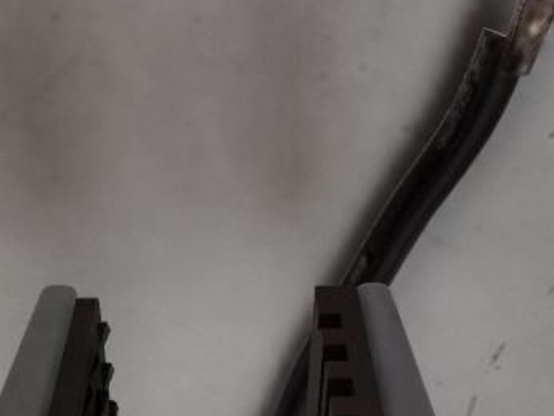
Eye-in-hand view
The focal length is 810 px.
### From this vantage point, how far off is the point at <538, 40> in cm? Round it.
Estimated at 8 cm.

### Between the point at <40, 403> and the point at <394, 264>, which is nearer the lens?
The point at <40, 403> is nearer the lens.

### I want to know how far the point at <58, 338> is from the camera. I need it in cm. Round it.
Estimated at 7 cm.

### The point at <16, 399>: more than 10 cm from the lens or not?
No.

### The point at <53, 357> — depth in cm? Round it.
Somewhere near 7 cm.

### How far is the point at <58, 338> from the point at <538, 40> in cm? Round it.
Estimated: 5 cm.

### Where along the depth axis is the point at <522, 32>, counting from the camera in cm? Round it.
8 cm or so.

